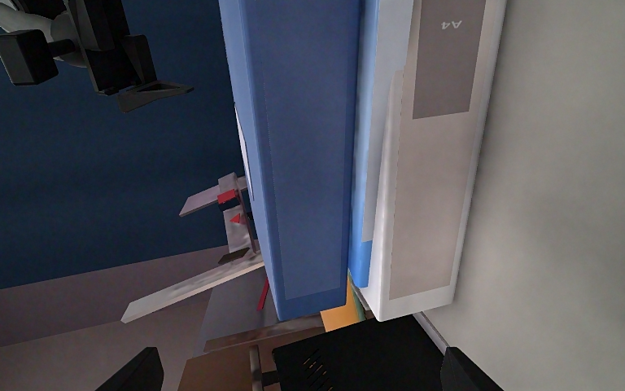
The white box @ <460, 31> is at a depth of 0.18 m.
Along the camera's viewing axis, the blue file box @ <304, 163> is 0.21 m out.
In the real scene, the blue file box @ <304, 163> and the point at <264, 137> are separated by 0.03 m, point to point.
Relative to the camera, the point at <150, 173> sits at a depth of 1.45 m.
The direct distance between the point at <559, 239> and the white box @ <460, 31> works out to 0.11 m.
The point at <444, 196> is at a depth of 0.22 m.
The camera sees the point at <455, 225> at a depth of 0.23 m.
